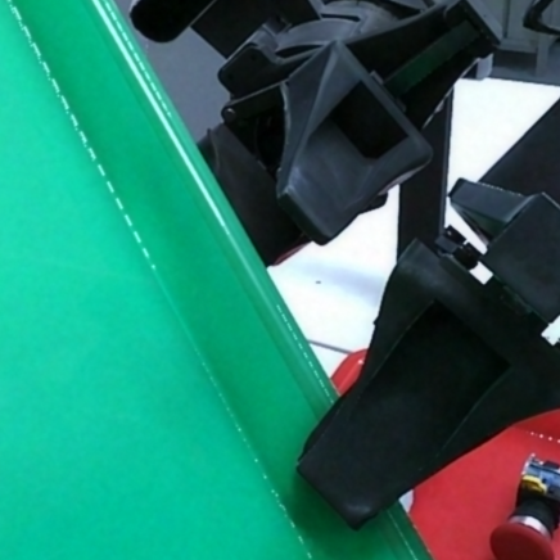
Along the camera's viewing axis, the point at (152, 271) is 28 centimetres out.
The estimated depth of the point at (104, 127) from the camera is 29 centimetres.
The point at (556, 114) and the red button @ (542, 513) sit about 39 centimetres from each other.
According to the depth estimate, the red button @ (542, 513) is 59 centimetres from the camera.
